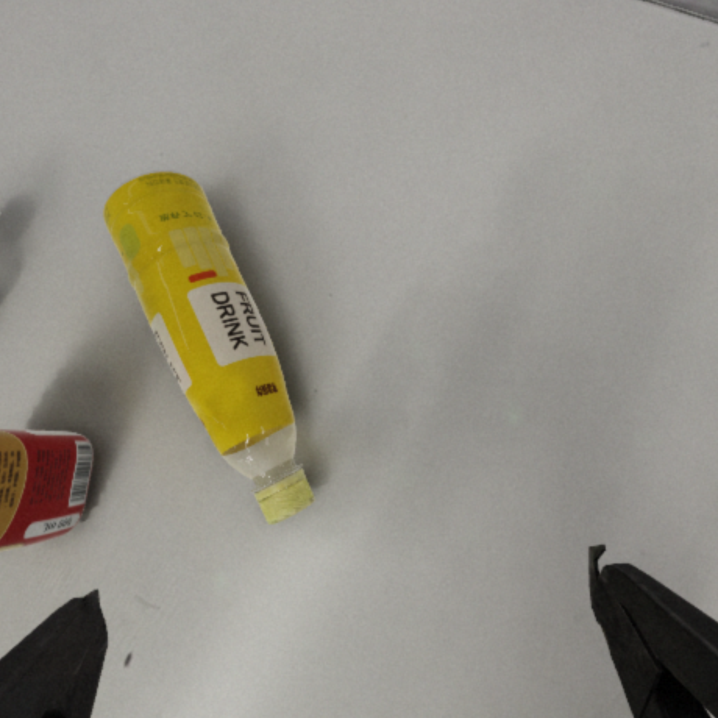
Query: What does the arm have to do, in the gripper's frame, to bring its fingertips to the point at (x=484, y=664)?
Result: 85 mm right; 172 mm down; 88 mm forward
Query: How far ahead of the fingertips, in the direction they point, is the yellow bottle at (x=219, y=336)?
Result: ~162 mm
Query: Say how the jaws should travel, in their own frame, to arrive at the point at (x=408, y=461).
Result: 50 mm right; 90 mm down; 156 mm forward
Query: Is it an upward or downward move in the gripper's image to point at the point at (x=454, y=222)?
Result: up
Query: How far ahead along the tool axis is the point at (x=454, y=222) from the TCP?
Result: ~251 mm
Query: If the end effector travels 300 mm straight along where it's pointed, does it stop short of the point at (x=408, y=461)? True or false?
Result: false
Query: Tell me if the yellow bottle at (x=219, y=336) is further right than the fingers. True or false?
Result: false
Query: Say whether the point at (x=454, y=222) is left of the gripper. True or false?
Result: false
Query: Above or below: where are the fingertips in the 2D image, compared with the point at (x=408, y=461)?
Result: below
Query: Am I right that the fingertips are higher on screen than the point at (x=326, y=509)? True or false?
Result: false
